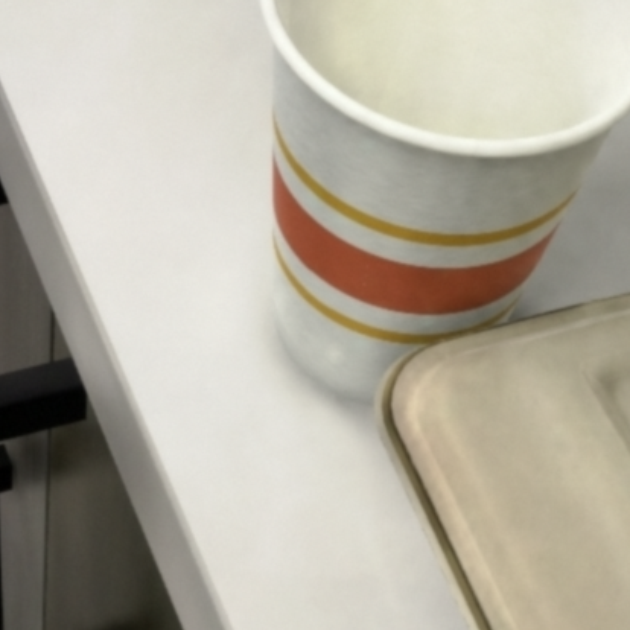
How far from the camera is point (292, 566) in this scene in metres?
0.436

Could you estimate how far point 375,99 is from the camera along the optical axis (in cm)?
46.7

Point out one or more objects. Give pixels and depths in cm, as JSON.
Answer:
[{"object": "paper cup", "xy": [387, 111], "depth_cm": 47.1}]

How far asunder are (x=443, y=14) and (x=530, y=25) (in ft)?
0.073

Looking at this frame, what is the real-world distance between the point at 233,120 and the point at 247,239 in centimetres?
4.5

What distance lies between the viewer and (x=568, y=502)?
0.376m

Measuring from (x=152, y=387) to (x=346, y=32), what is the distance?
102 millimetres

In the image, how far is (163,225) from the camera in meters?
0.497

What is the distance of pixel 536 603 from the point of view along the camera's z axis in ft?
1.237

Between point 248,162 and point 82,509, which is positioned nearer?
point 248,162

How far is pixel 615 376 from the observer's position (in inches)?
15.40

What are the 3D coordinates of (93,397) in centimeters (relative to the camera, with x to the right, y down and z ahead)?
(-6.1, 2.3, 49.7)

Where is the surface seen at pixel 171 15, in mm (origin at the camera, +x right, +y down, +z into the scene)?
(-43, -90, 548)

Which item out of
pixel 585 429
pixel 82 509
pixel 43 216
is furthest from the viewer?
pixel 82 509

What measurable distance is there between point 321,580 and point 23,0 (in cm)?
21.1

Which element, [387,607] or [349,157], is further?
[387,607]

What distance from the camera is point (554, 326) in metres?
0.431

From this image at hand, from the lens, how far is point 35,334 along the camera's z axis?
66.3 centimetres
